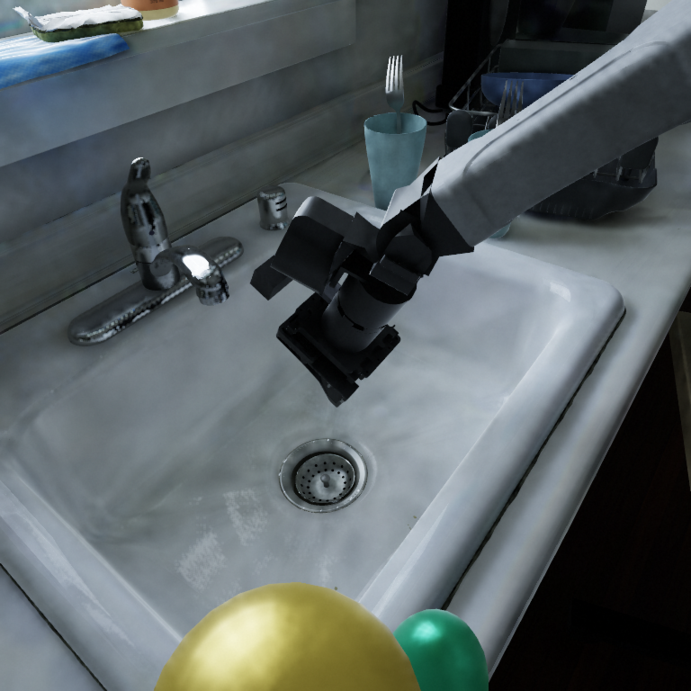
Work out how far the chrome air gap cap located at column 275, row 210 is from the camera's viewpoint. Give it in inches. 30.2
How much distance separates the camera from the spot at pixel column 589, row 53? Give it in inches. 37.9
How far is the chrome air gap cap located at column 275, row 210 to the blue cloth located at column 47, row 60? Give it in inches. 12.4
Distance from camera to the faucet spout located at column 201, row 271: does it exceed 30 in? No.
